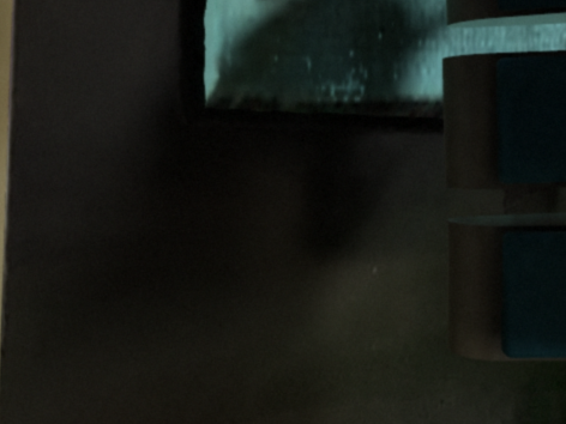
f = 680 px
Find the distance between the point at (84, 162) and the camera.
12.9 cm
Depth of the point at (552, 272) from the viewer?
12.1 cm
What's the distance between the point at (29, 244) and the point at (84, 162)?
1.9 cm
